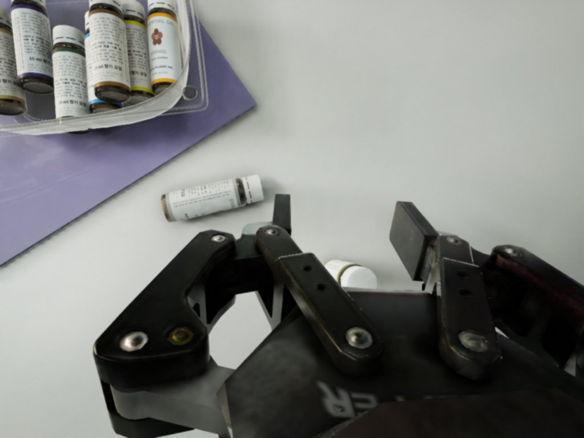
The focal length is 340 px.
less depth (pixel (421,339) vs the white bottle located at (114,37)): pixel (421,339)
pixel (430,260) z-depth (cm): 13.2
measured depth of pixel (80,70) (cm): 26.0
